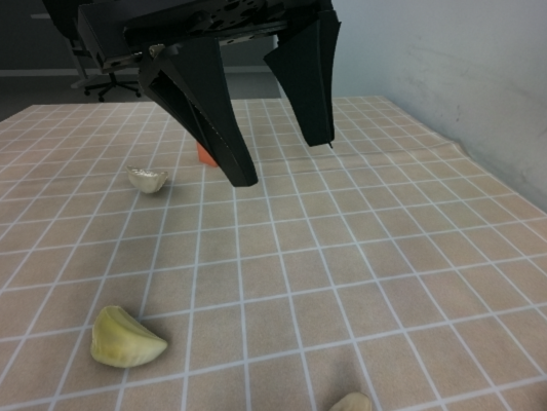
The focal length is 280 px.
<question>Can you tell how far the white dumpling seen at (147, 184) is from the camera in millimetres?</question>
<answer>348</answer>
<question>Can you tell how far the point at (129, 263) is from the camera in millimetres?</question>
<answer>271</answer>
<question>Can you tell how far the light green dumpling seen at (116, 348) is from the camera in millimetres?</question>
<answer>187</answer>
<question>Can you tell how far the point at (96, 409) is from the camera in millimetres?</question>
<answer>177</answer>
<question>Can you tell how far the point at (42, 339) is from the camera in millimetres?</question>
<answer>215</answer>
<question>Can you tell how far the point at (313, 336) is from the camera in millimetres?</question>
<answer>207</answer>
<question>Give the depth of the point at (166, 293) relative to the camera. (Unit: millimetres)</question>
<answer>243</answer>
